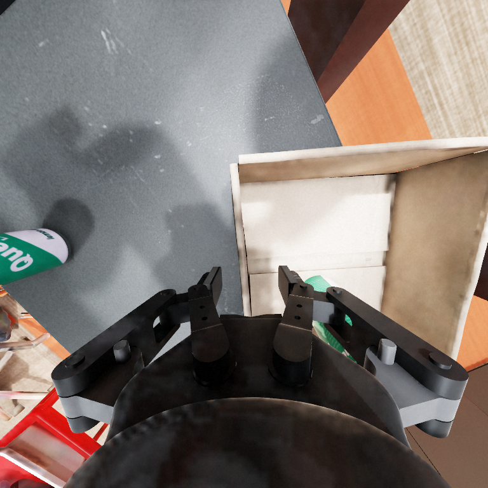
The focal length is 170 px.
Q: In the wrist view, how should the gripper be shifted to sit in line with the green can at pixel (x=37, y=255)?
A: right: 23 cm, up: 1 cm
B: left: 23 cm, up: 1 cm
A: B
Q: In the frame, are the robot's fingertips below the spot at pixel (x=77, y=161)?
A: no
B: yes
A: B
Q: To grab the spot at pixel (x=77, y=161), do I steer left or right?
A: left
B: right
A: A
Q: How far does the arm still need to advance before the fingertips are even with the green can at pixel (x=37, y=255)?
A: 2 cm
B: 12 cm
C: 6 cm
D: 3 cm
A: D
